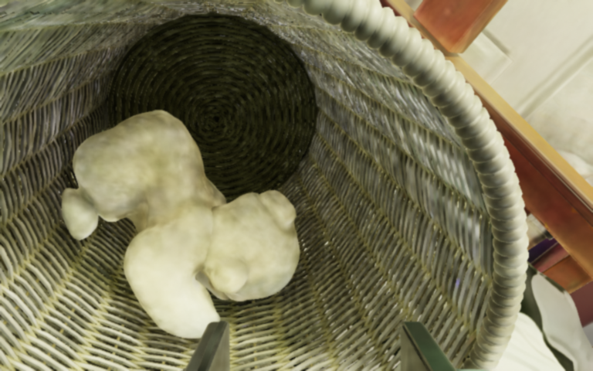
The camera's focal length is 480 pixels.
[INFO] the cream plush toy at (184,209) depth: 0.306m
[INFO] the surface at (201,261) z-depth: 0.303m
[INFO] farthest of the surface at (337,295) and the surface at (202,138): The surface at (202,138)
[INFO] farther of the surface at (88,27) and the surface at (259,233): The surface at (259,233)
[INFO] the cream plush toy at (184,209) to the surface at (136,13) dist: 0.120m
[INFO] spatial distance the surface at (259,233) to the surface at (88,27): 0.154m
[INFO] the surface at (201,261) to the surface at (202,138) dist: 0.162m
